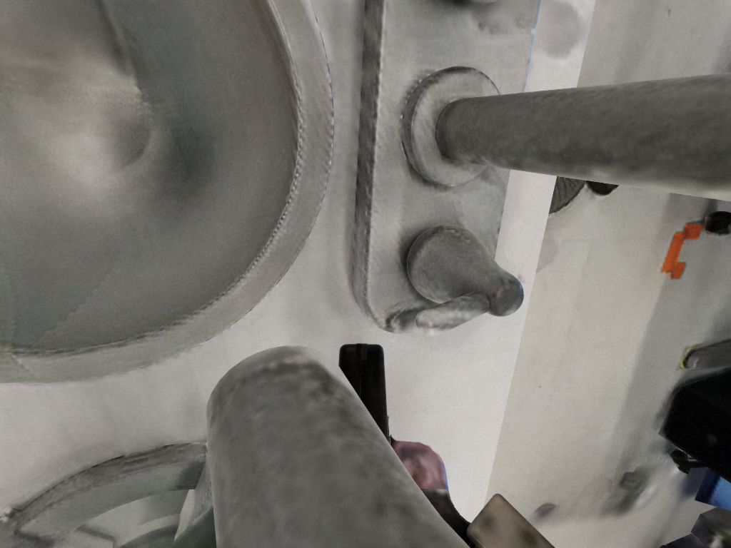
farther object (pixel column 724, row 292 | the toy tap knob @ column 460, row 271) = pixel column 724, row 292
pixel column 18, row 306-pixel column 532, row 490 closer to camera = pixel column 18, row 306
the toy tap knob @ column 460, row 271 distance from pixel column 18, row 306 = 0.147 m
pixel column 114, row 70 range from camera = 0.145 m
farther from camera (pixel column 34, row 325 vs pixel column 510, row 257) = pixel column 510, row 257
pixel column 532, row 490 / pixel column 185, row 420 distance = 1.250 m
range to pixel column 185, row 420 = 0.146 m
